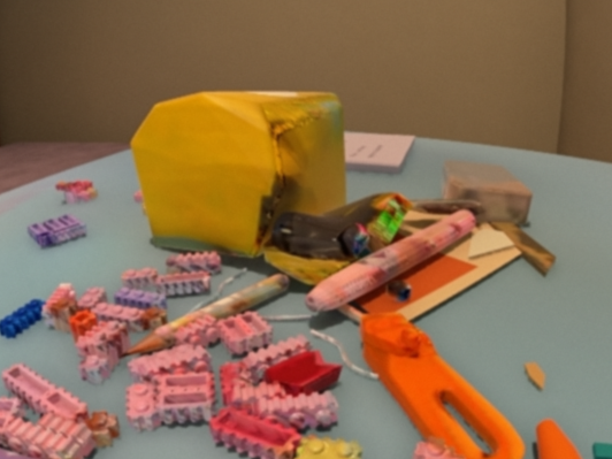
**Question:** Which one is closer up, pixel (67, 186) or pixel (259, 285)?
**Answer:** Pixel (259, 285)

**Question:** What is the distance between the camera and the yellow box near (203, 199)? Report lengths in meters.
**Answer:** About 0.208 meters

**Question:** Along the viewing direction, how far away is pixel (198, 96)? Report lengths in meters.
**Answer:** About 0.198 meters

